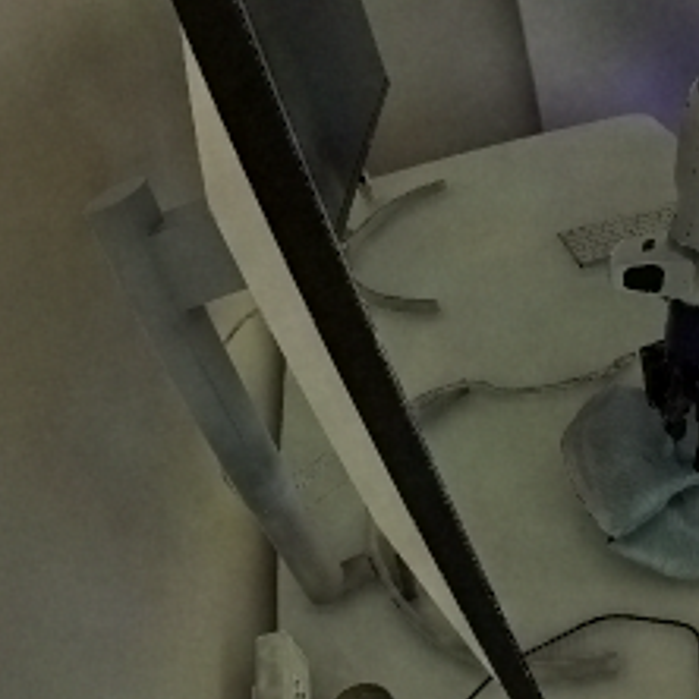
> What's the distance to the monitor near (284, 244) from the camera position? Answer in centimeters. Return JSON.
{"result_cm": 19.6}
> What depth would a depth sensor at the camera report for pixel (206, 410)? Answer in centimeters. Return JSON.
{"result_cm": 56.1}
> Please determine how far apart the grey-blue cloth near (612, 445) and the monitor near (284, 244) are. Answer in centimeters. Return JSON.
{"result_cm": 53.7}
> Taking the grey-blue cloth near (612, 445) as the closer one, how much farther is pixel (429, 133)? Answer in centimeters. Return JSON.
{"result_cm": 101.2}
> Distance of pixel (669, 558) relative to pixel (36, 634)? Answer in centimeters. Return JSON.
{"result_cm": 49.2}
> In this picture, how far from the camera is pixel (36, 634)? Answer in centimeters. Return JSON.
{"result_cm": 38.8}
